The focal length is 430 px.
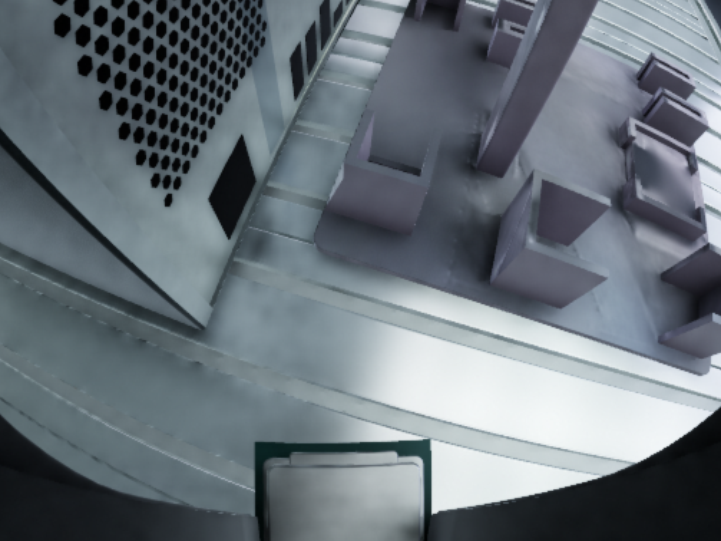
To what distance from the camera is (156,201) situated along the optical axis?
0.107 m

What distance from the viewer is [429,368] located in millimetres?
166

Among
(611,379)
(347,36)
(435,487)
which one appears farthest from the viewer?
(347,36)

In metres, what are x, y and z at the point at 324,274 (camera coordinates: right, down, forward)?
(-0.015, 0.002, 0.178)

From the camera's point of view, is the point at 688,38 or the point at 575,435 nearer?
the point at 575,435

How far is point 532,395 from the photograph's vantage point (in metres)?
0.164

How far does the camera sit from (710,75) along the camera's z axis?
0.267 meters

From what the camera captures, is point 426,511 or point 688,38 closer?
point 426,511

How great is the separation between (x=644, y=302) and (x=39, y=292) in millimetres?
297

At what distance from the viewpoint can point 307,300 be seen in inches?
6.82

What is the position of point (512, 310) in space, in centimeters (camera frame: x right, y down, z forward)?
(6.4, 1.7, 17.3)

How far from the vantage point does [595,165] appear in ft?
0.671

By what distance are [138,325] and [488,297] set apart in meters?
0.151

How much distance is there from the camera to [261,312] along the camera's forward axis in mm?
170

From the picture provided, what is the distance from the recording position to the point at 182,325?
0.166 m

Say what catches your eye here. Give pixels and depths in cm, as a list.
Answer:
- silver processor chip [334,505]: 8.0 cm
- parts holder tray [551,231]: 18.0 cm

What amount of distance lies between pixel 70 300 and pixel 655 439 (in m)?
0.284

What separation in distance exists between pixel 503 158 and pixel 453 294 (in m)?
0.066
